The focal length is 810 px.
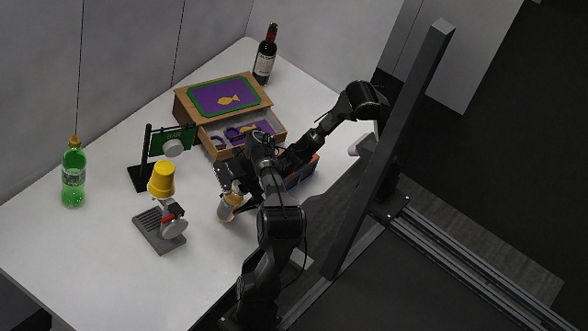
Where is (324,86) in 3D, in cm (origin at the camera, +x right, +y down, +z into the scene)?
(10.3, -26.4, 272.8)

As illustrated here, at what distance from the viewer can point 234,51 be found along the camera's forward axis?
2746 mm

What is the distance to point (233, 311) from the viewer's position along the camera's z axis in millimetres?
2031

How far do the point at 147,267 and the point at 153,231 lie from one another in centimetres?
10.5

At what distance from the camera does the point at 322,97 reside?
2.69 meters

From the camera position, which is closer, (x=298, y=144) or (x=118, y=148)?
(x=298, y=144)

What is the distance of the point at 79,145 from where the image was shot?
201.9 cm

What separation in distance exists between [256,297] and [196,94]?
74.8 cm

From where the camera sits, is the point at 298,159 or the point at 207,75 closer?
the point at 298,159

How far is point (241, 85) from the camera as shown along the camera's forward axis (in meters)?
2.49

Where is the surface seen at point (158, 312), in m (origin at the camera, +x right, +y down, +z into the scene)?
(-0.338, 0.366, 2.029)

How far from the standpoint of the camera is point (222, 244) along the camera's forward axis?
86.98 inches

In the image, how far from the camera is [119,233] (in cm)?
215.6

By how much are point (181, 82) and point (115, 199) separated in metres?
0.53

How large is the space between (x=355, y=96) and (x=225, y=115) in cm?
46.5

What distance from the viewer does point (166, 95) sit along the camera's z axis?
2.54m
